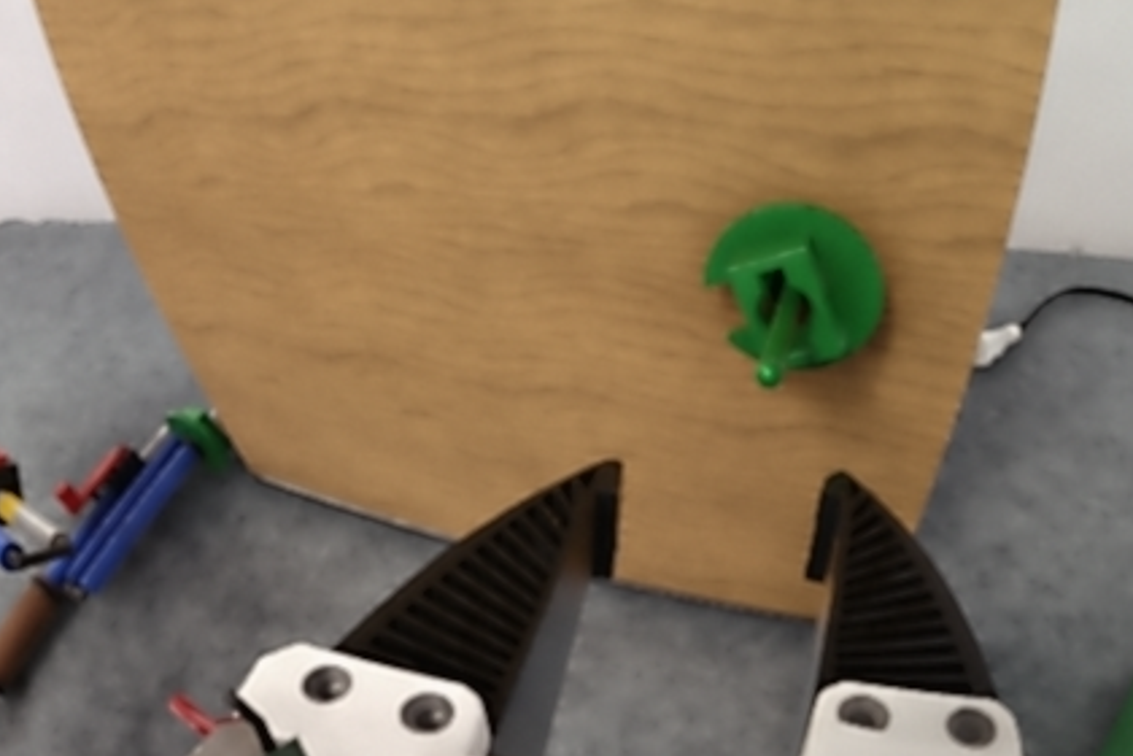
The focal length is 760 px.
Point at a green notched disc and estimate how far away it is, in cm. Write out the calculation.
Pixel: (848, 260)
Endpoints: (794, 203), (794, 369)
Apparent size = 369 - 203 = 166 px
Physical size: about 3.2 cm
Distance from the camera = focal length * physical size / apparent size = 760 * 3.2 / 166 = 14.7 cm
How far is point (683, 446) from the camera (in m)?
0.20
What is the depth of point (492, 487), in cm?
23.8
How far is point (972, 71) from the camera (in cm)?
11.6
